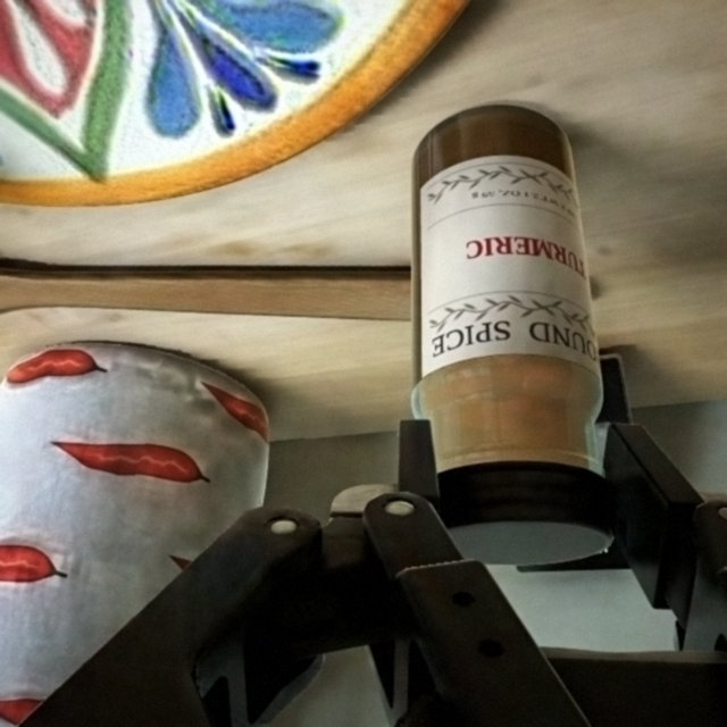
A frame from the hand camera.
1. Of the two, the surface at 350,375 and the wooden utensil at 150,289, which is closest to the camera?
The nearer one is the wooden utensil at 150,289.
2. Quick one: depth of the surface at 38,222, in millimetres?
The surface at 38,222 sits about 258 millimetres away.
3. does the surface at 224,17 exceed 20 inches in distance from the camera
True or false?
false
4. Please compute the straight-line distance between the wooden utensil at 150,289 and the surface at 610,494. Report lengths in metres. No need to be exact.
It comes to 0.18 metres.
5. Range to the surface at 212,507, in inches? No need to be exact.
It's 13 inches away.
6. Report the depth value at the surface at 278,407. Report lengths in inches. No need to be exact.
Its depth is about 15 inches.
